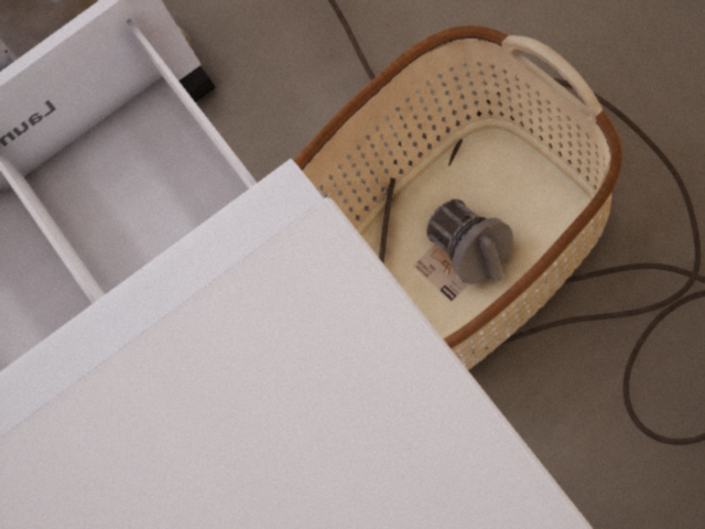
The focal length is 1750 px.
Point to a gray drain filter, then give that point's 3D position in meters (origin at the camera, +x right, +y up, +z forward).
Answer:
(477,236), at (0.111, 0.025, 1.559)

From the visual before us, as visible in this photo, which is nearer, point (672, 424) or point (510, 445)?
point (510, 445)

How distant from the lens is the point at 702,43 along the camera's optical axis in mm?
1666

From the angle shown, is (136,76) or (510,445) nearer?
(510,445)

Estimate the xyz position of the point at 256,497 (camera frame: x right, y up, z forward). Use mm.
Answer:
(-38, -92, 690)

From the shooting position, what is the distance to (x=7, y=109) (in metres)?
0.819

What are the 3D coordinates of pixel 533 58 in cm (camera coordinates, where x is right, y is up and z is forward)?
(17.6, 19.9, 169.7)

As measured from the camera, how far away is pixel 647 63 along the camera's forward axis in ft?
5.481

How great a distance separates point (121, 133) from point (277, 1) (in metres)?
0.942

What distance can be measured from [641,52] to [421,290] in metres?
0.316

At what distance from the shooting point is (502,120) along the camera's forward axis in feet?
5.456

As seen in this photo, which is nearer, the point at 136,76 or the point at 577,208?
the point at 136,76

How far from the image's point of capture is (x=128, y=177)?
853 millimetres

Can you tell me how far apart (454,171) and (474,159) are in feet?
0.072

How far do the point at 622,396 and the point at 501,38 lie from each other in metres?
0.334

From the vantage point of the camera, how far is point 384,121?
5.223 feet

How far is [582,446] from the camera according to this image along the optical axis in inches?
60.82

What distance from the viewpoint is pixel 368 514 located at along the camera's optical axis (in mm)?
678
